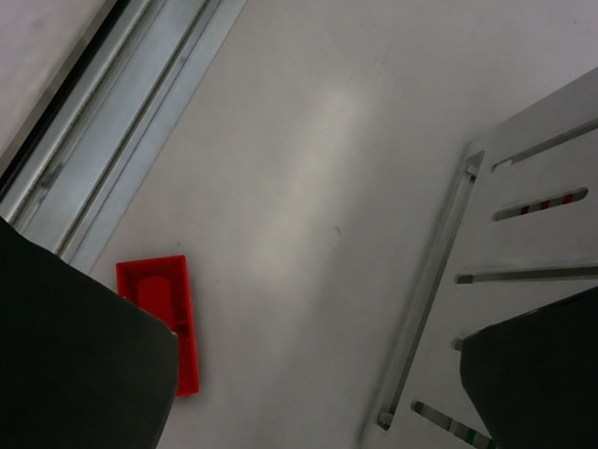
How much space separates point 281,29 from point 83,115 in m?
0.132

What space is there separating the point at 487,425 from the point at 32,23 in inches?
10.77

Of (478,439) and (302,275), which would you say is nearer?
(478,439)

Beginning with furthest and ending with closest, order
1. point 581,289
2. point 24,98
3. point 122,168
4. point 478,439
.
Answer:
point 122,168 > point 24,98 > point 478,439 > point 581,289

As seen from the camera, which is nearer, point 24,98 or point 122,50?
point 24,98

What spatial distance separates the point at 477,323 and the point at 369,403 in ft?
0.273

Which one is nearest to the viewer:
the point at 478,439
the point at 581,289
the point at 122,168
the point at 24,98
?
the point at 581,289

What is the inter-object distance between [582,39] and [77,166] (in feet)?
1.130

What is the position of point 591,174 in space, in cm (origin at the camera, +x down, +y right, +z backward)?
(-1.8, 10.5, -15.4)

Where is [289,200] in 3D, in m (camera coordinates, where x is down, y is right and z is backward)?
(-0.014, -0.006, -0.237)

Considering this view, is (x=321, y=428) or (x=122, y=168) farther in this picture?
(x=122, y=168)

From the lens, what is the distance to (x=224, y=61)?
24.3 centimetres

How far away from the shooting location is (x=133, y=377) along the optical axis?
0.216 ft

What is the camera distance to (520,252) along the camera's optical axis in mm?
171

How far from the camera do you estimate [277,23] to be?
254mm

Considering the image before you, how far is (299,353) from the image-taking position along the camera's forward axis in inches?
8.81

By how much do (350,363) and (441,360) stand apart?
2.21 inches

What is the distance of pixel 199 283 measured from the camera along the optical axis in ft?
0.721

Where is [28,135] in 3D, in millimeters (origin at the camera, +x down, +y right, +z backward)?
(-49, -149, -221)

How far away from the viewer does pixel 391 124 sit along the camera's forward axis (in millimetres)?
257

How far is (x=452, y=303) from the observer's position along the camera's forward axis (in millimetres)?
199

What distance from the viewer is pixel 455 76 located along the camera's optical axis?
0.891 ft

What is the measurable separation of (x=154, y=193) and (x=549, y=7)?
11.61 inches
